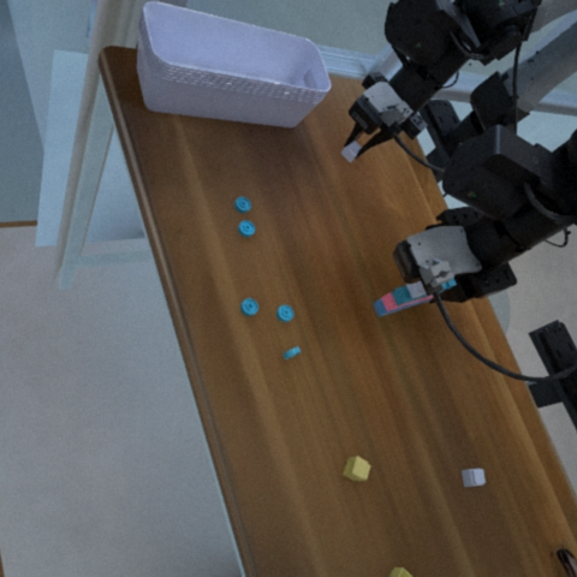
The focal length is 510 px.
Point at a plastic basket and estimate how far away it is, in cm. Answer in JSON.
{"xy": [289, 63], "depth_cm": 70.9}
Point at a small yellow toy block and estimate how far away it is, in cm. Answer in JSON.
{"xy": [354, 473], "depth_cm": 54.8}
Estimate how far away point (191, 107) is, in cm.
62.4
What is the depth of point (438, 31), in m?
0.58
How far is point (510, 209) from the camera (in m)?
0.46
